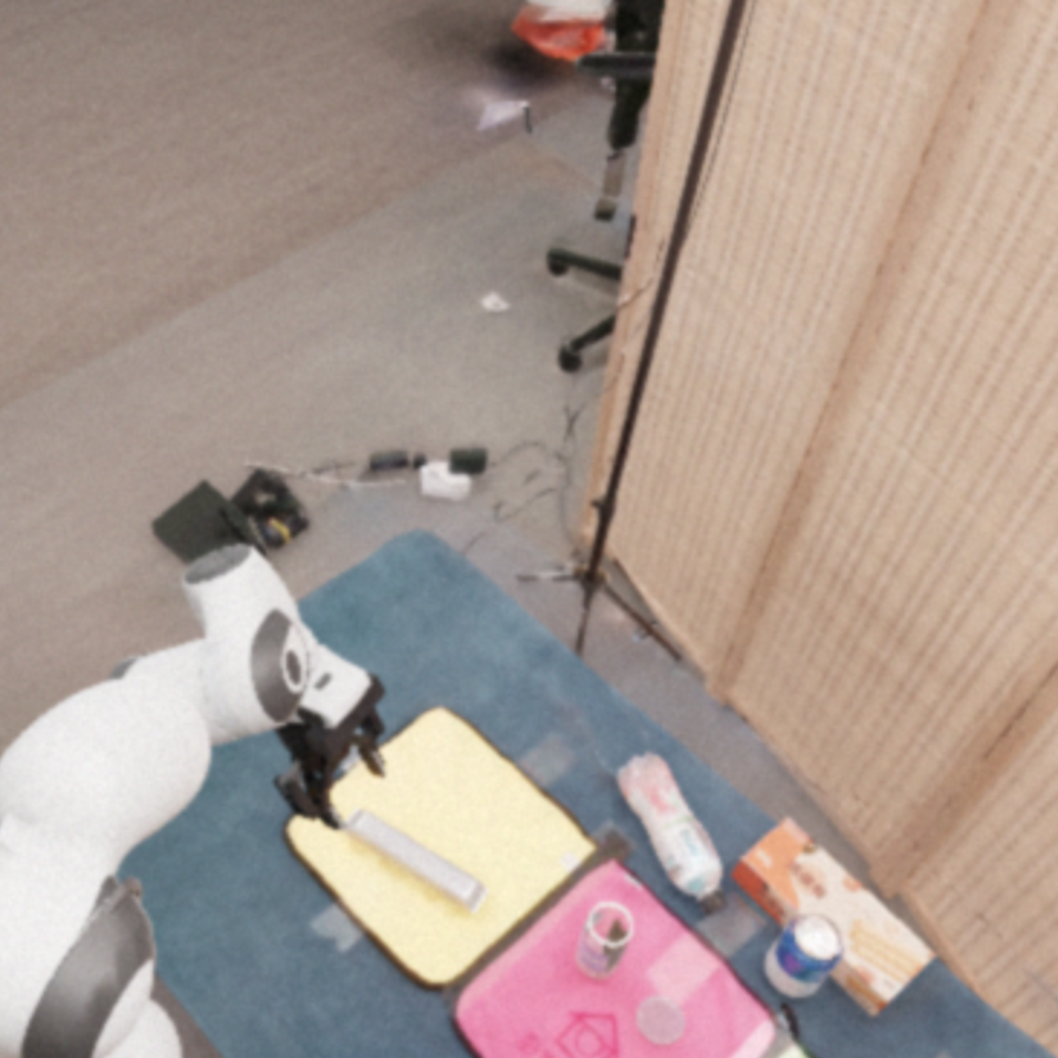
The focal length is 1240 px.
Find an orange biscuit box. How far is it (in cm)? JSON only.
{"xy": [883, 940], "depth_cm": 141.8}
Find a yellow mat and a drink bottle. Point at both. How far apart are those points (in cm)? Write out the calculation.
Yellow mat: pixel (414, 929), depth ≈ 146.4 cm
Drink bottle: pixel (672, 822), depth ≈ 149.0 cm
Difference in the image plane ≈ 33.3 cm
Depth difference = 149.0 − 146.4 = 2.6 cm
Total distance = √(difference in the image plane² + depth difference²) = √(33.3² + 2.6²) = 33.4 cm
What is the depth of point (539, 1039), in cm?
139.3
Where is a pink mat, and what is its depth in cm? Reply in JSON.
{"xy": [573, 1036], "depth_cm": 139.5}
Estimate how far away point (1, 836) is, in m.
0.758
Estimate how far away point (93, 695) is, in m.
0.832
